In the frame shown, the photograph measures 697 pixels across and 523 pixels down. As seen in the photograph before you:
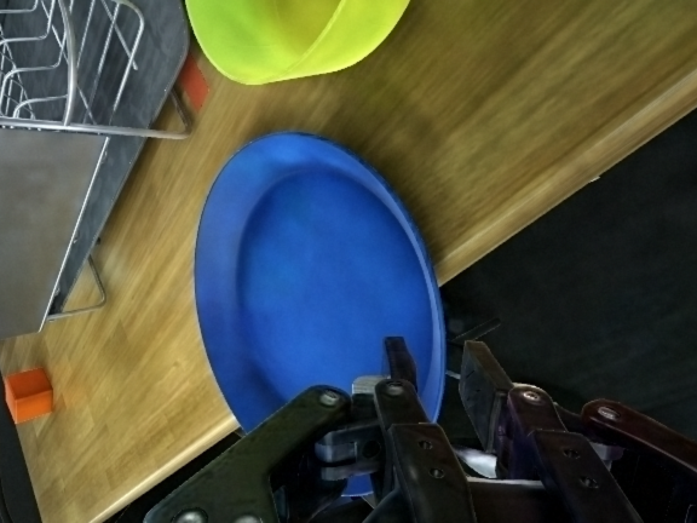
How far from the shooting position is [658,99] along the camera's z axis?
137 mm

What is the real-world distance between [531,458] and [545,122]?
0.113 metres

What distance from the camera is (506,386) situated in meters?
0.135

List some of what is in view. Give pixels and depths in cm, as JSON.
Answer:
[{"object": "grey dish rack", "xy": [19, 273], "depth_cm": 33.2}, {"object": "orange cube", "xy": [36, 397], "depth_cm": 65.2}]

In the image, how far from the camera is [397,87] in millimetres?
197

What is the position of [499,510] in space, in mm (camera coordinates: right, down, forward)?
(29, 48, 87)

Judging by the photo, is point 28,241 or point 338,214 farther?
point 28,241

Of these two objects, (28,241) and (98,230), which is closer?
(28,241)

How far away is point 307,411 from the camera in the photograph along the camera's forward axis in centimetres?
11.1

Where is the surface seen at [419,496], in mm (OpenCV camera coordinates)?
(13, 42, 80)

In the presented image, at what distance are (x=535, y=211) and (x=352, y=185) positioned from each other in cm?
8.5

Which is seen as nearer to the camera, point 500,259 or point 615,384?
point 615,384

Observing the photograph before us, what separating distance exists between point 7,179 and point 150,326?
0.184 m

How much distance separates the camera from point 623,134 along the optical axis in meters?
0.146

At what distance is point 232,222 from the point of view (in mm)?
278

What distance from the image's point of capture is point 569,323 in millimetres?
888

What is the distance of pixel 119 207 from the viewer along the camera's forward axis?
415mm

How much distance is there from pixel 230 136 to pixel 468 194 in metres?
0.169
